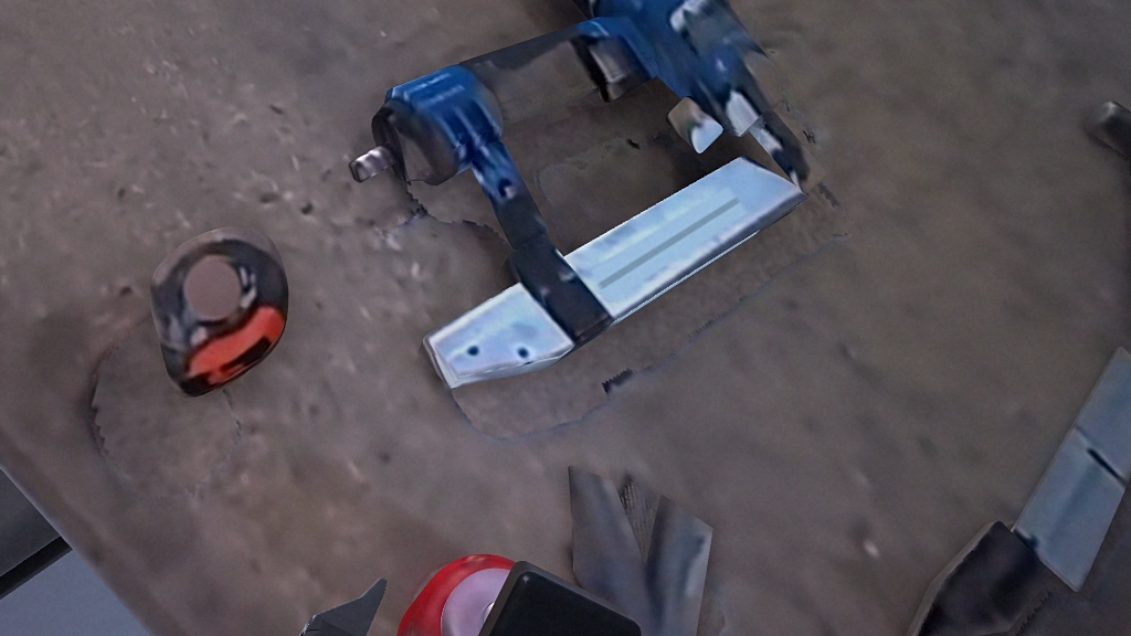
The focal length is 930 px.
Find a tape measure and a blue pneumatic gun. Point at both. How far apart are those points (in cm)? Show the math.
Tape measure: at (239, 276), depth ≈ 52.1 cm
Blue pneumatic gun: at (596, 54), depth ≈ 62.2 cm
Gap in the image plane ≈ 25.4 cm
Depth gap = 62.2 − 52.1 = 10.1 cm
Distance = √(gap in the image plane² + depth gap²) = √(25.4² + 10.1²) = 27.3 cm
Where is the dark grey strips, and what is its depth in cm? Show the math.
Location: (654, 587)
Edges: (572, 544), (706, 566)
Size in the image = √((706 − 572)² + (566 − 544)²) = 136 px
Real size ≈ 8.8 cm
Distance from the camera = focal length × real size ÷ size in the image = 930 × 8.8 ÷ 136 = 60.2 cm
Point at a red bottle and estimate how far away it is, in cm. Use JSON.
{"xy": [442, 590], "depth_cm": 38.8}
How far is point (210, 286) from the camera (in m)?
0.514
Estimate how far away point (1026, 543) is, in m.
0.657
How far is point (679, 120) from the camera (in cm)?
63.2
